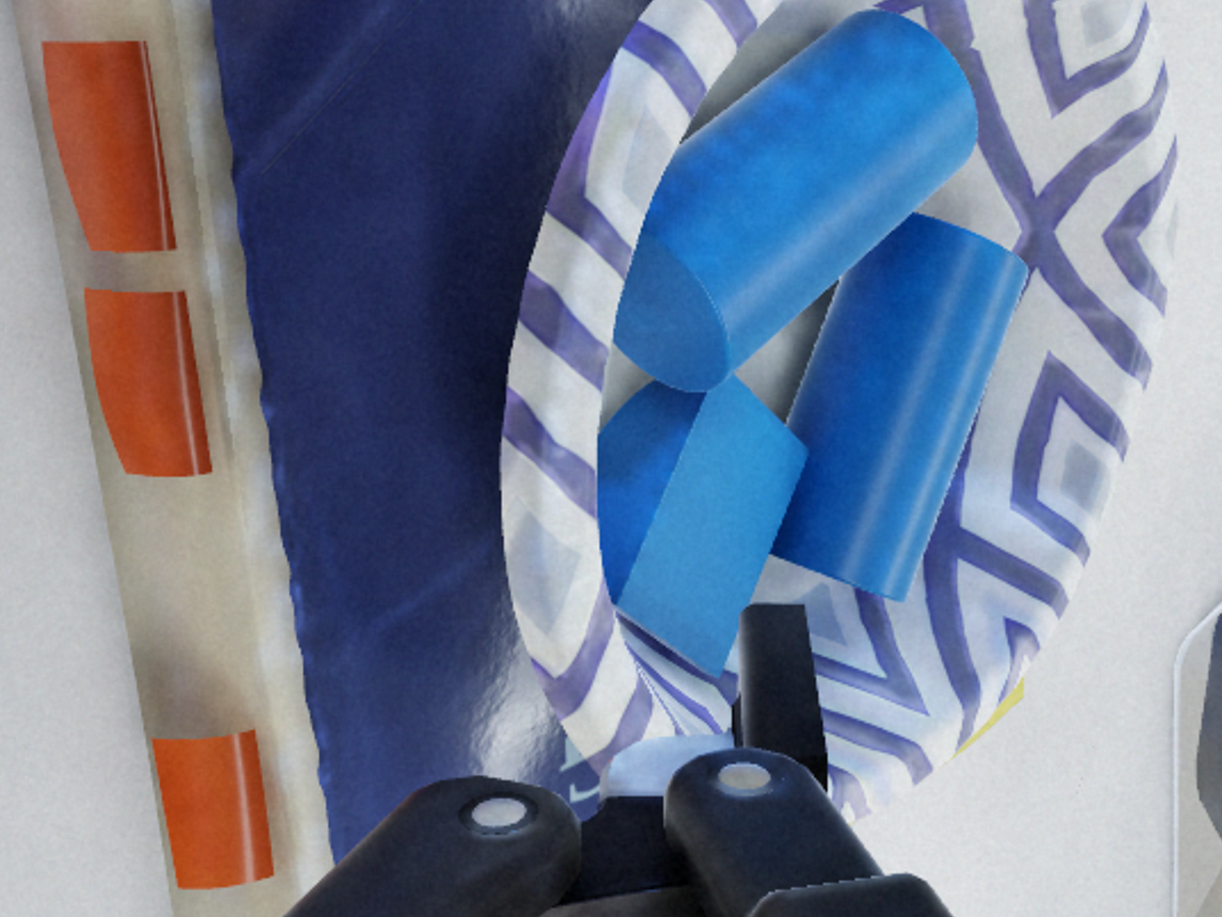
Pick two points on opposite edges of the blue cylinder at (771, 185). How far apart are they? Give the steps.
Physical span: about 2.9 cm
Endpoints: (713, 120), (847, 271)
Span in the image = sqrt((847 - 713)^2 + (271 - 120)^2) = 202 px
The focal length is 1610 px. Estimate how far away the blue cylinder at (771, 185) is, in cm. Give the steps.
Depth = focal length * physical span / span in the image = 1610 * 2.9 / 202 = 23.1 cm
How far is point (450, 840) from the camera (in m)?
0.11
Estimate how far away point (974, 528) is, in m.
0.29
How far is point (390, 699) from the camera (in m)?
0.23
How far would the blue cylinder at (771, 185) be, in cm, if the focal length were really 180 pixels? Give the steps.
Depth = focal length * physical span / span in the image = 180 * 2.9 / 202 = 2.6 cm
